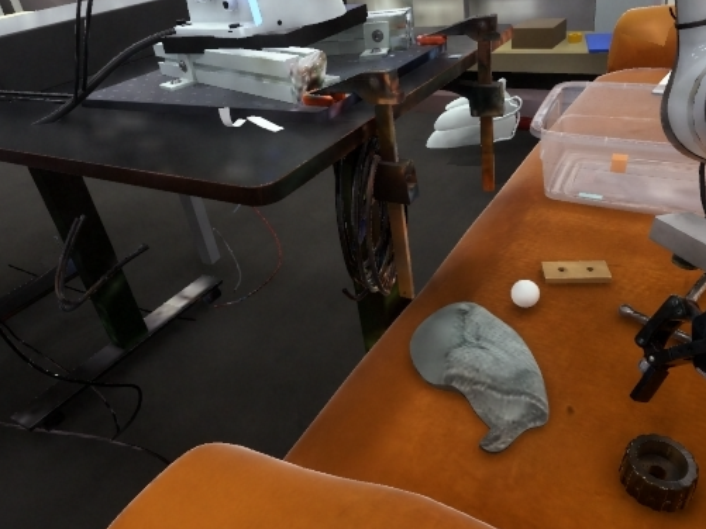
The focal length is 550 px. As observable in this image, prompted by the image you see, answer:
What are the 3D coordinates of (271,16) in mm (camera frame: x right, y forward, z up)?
(-91, 613, 277)

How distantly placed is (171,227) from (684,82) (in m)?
1.914

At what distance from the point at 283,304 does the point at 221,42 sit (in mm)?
1005

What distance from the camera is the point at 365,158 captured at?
1.808 ft

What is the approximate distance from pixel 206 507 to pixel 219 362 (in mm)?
1058

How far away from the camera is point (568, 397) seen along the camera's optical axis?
594 mm

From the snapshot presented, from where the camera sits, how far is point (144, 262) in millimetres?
1905

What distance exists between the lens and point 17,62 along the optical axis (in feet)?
2.761

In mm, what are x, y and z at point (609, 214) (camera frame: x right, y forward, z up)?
(418, 891, 82)

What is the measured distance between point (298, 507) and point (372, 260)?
0.787 ft

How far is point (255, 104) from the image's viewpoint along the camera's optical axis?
1.938 feet

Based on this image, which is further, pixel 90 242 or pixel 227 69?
pixel 90 242

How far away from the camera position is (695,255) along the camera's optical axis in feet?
1.290

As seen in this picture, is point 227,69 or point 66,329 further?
point 66,329

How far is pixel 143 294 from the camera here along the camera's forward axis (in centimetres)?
173.2

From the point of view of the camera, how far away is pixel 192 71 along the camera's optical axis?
708 millimetres

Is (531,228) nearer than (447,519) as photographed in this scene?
No

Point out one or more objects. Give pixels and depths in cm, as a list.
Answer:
- coiled cable (355, 194): 53.8 cm
- dark scalloped ring (633, 470): 48.3 cm
- small tan block (553, 270): 76.6 cm
